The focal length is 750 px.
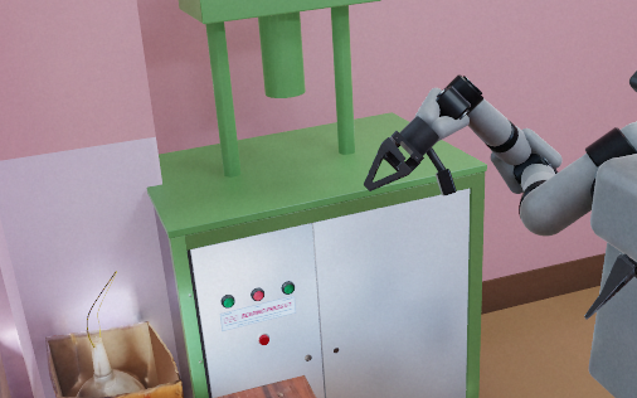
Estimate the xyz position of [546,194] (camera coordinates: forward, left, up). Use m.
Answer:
(1.250, -0.376, 0.007)

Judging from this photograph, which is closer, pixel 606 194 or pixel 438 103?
pixel 606 194

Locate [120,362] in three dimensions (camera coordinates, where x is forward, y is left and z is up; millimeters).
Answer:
(2126, 565, -464)

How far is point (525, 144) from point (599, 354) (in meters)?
0.42

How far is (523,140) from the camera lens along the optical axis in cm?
146.8

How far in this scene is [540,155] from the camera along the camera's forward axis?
1.50 m

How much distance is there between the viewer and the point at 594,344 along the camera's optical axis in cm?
128.7

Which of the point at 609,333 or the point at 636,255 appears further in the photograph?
the point at 609,333

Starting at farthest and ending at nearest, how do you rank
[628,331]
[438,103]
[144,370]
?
[144,370] > [438,103] > [628,331]

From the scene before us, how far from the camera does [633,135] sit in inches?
47.51

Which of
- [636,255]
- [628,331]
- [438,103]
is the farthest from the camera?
[438,103]

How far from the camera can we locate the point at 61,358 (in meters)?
2.07

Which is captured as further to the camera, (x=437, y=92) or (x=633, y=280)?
(x=437, y=92)

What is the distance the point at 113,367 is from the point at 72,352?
126mm

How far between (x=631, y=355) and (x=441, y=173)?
1.365 ft

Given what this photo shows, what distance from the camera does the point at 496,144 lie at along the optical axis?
1.44 metres

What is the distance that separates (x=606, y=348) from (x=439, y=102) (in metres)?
0.49

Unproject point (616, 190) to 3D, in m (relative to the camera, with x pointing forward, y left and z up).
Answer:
(1.123, -0.440, 0.012)

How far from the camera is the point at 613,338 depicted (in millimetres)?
1236

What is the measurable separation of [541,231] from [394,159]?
0.28 m

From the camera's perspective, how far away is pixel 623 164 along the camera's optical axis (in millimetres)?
1134

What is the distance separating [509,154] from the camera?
1.47 m

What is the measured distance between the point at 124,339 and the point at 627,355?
1.38 m
